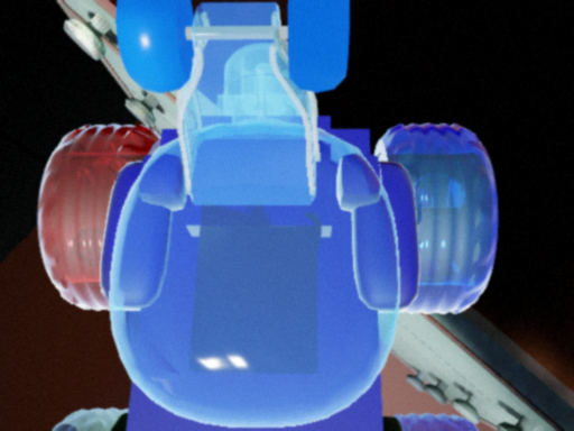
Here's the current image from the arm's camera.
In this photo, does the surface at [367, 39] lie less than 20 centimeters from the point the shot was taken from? no
